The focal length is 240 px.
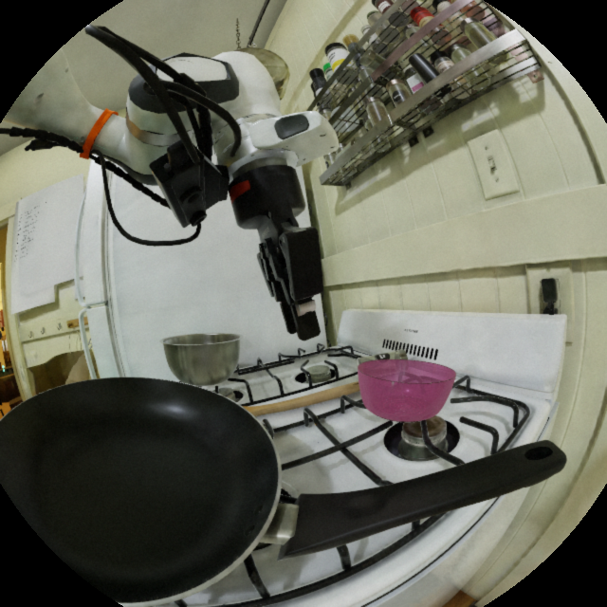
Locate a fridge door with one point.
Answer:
(99, 323)

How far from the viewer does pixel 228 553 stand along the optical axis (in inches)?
3.27

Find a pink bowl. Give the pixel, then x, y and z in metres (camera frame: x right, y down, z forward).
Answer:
(388, 390), at (0.081, 0.083, 0.213)

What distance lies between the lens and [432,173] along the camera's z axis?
394mm

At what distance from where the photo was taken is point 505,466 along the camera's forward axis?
0.08m

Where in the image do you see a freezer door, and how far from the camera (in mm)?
[94,248], 500 mm

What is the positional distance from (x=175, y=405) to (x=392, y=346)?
43.1 cm

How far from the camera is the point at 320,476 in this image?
0.736 ft

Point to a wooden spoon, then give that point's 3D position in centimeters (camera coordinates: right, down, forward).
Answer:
(253, 410), at (-7.6, 16.4, 34.3)

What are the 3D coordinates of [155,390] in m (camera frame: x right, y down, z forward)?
(-0.182, 0.106, 0.246)

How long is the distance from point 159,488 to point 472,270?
1.751ft

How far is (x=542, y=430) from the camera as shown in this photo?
0.547 feet

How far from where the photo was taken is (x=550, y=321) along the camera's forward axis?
0.20m

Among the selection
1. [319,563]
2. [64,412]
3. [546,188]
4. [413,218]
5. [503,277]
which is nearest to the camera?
[319,563]

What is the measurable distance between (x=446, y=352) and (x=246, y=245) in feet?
1.92

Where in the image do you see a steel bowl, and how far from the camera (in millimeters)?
[219, 357], 411 millimeters

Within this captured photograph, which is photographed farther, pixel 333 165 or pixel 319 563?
pixel 333 165

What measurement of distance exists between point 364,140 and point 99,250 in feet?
2.44

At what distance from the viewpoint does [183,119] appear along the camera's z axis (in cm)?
15.8

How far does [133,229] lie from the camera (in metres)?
0.56

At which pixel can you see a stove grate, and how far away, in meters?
(248, 564), 0.081 meters

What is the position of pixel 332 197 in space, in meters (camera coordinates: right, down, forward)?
(0.094, -0.345, 0.738)

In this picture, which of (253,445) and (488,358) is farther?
(488,358)
